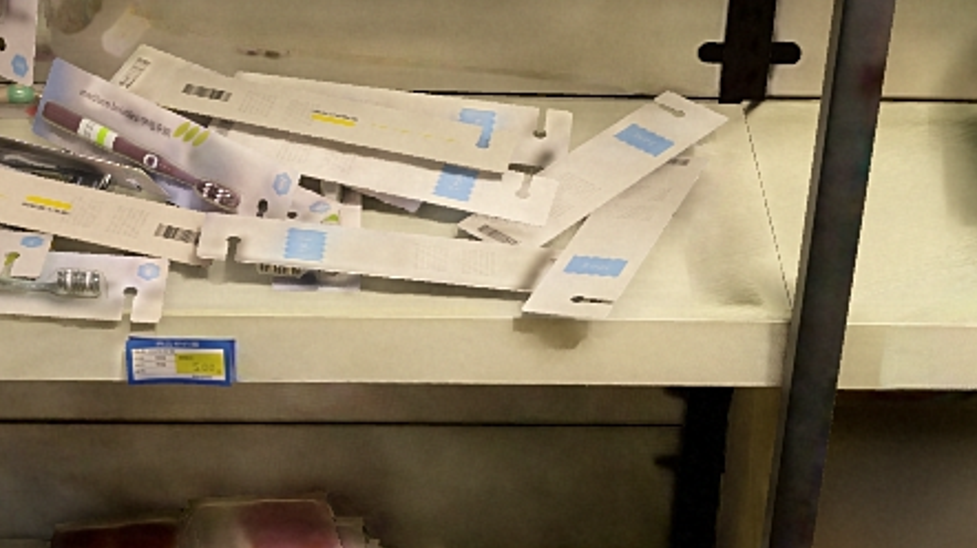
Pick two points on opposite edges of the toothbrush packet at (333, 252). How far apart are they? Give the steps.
Real span ≈ 21.9 cm
Edge pixels: (199, 239), (545, 275)
Span in the image = √((545 - 199)² + (275 - 239)²) = 348 px
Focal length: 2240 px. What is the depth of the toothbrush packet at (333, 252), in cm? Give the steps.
Depth = focal length × real span / span in the image = 2240 × 21.9 / 348 = 141.0 cm
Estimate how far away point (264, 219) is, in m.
1.437
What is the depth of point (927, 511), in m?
1.574
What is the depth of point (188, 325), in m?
1.395
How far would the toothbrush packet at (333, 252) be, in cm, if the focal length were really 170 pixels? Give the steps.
Depth = focal length × real span / span in the image = 170 × 21.9 / 348 = 10.7 cm
